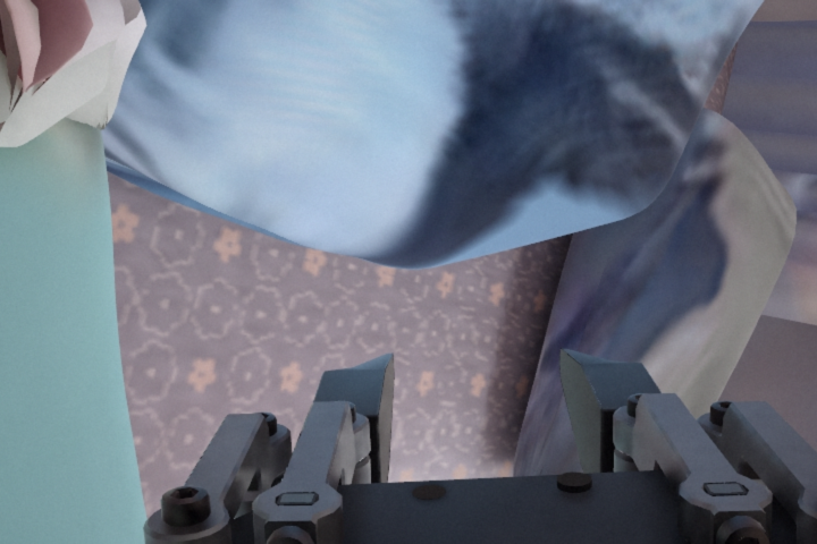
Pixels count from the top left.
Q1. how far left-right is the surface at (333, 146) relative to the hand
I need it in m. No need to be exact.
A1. 0.07 metres to the left

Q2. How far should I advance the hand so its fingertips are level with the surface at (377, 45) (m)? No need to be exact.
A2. 0.39 metres

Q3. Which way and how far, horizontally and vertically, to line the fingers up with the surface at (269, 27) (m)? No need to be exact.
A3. 0.10 metres to the left, 0.08 metres up

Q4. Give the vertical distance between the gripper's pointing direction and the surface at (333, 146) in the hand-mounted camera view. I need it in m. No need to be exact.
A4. 0.01 metres up

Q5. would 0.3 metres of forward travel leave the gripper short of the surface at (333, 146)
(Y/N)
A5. Y

